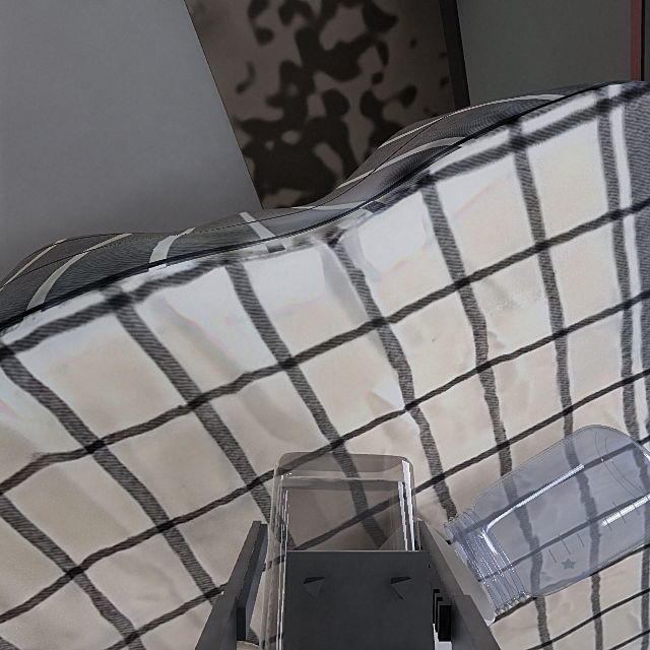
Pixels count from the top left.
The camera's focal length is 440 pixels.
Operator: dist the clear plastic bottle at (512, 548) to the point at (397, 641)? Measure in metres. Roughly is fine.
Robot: Estimated: 0.20 metres.
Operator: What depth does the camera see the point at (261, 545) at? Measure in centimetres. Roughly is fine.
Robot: Estimated at 17 centimetres.
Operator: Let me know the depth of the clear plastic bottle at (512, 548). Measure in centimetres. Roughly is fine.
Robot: The camera is 25 centimetres from the clear plastic bottle at (512, 548).
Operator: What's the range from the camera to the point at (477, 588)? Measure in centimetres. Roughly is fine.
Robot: Roughly 27 centimetres.
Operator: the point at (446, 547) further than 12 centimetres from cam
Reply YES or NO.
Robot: YES.
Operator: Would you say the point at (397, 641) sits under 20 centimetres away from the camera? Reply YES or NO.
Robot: YES.
